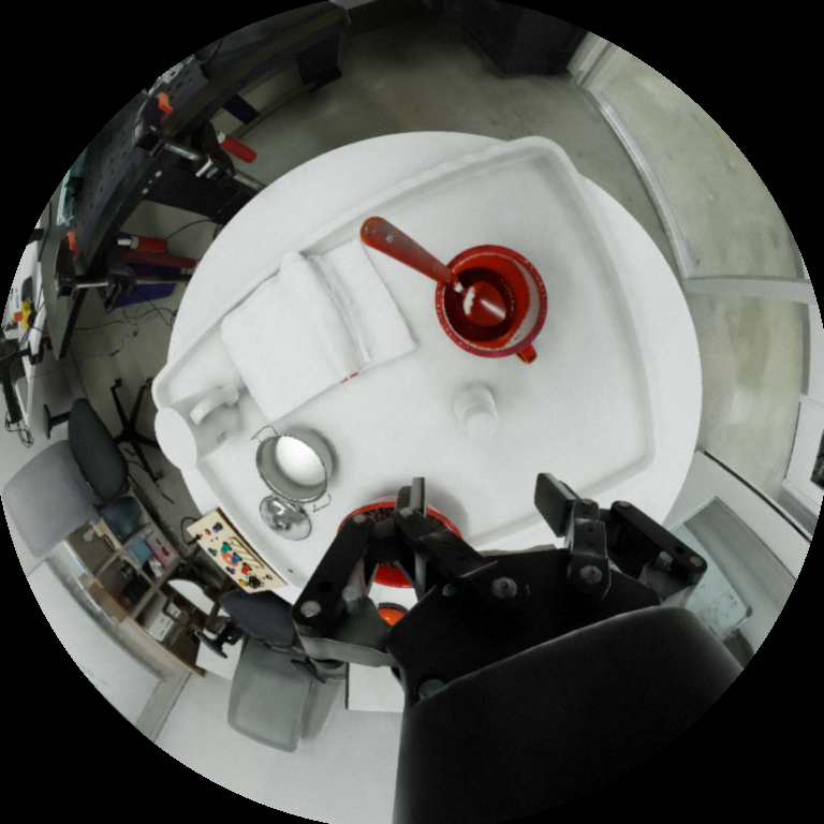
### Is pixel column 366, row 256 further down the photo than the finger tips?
no

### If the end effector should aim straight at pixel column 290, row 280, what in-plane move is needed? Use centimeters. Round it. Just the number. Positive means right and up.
(-17, 15)

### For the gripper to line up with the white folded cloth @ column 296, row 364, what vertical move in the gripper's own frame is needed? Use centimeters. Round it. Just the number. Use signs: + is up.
7

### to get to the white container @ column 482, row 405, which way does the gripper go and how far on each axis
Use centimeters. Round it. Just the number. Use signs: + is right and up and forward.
(2, 3, 11)

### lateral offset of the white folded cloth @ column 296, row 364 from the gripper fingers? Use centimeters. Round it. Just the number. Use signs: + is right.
-17

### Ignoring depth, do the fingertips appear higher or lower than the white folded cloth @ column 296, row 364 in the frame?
lower

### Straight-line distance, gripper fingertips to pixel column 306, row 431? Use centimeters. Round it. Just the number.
24

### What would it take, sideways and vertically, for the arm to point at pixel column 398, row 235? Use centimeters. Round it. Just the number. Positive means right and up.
(-5, 15)

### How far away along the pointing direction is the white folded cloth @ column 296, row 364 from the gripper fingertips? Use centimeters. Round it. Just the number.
15

